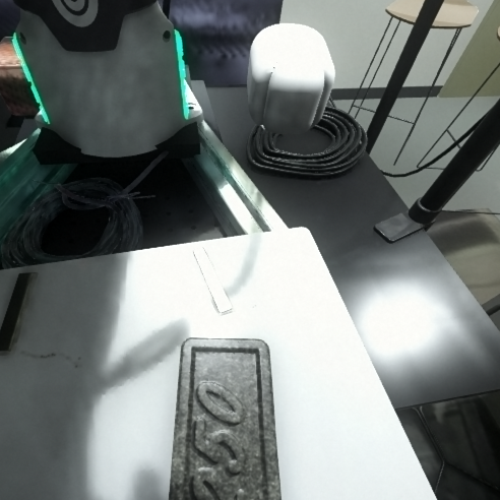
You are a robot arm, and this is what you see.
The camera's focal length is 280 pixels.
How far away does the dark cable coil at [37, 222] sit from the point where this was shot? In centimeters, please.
28 centimeters or so.
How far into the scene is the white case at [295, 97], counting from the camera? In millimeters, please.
Its depth is about 346 millimeters.
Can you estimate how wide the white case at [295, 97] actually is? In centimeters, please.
About 12 centimeters across.
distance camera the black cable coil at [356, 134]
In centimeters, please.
Estimated at 42 centimeters.
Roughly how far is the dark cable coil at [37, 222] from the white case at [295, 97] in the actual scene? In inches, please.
Straight line: 13 inches.
